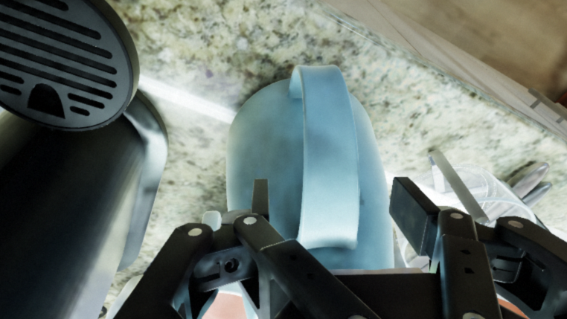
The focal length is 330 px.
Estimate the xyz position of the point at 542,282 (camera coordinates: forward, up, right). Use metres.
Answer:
(0.111, -0.042, 0.088)

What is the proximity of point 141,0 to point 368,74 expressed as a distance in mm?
177

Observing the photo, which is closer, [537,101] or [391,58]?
[391,58]

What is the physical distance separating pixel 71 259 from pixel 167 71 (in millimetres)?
150

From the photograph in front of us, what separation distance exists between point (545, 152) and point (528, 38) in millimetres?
1099

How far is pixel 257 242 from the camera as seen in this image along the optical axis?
10.4 cm

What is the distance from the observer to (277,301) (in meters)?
0.098

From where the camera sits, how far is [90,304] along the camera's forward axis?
234 mm

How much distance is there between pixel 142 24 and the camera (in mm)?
235

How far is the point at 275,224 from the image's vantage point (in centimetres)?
17.8

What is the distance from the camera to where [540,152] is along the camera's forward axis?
1.079 feet

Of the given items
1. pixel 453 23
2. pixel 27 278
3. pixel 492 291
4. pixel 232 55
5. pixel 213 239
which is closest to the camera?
pixel 492 291

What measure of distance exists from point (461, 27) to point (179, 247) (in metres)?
1.291

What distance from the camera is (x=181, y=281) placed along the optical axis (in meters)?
0.089

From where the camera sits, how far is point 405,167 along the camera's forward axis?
333 millimetres

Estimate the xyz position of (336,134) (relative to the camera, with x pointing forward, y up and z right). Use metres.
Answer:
(0.151, 0.012, 0.025)

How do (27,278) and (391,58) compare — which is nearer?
(27,278)
